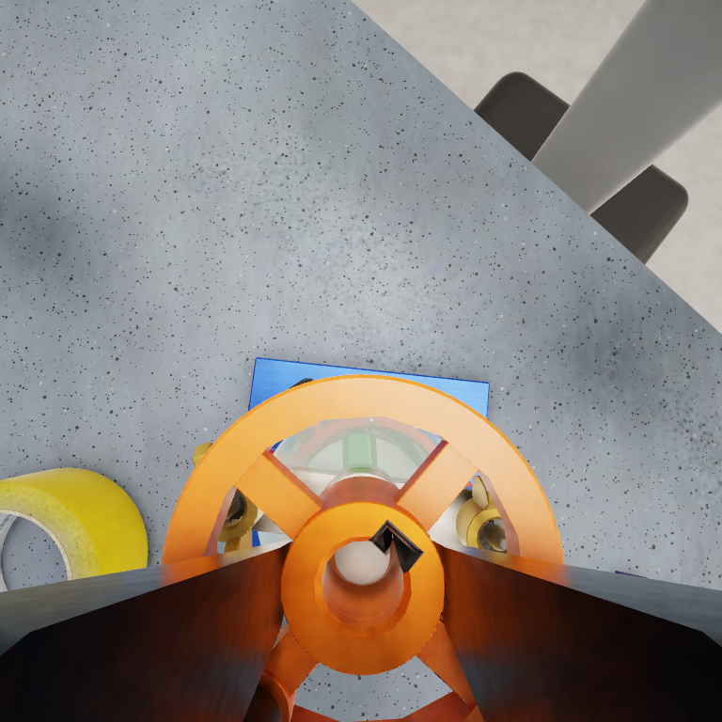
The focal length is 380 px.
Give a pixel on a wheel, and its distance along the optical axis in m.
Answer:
(324, 525), 0.087 m

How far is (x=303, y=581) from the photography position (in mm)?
85

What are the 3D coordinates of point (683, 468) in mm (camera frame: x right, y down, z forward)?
(206, 69, 244)

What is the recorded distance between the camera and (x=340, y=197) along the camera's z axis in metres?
0.263

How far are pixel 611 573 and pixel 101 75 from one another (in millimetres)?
389

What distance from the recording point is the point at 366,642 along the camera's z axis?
0.084 metres

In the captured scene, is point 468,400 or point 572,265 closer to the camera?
point 468,400

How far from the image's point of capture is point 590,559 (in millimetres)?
238

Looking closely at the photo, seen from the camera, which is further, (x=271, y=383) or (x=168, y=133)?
(x=168, y=133)

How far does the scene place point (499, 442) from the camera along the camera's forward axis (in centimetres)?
9.2

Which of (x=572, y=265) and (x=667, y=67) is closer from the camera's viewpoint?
(x=572, y=265)

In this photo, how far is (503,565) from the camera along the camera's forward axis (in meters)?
0.062

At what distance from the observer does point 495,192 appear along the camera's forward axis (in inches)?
10.36

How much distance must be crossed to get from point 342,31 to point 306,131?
0.081m

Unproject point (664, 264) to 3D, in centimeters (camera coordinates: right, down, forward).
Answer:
(81.5, -25.9, 102.5)

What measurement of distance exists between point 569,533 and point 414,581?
0.204 m

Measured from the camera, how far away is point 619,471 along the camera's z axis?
0.243m

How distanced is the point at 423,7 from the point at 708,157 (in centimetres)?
90.8
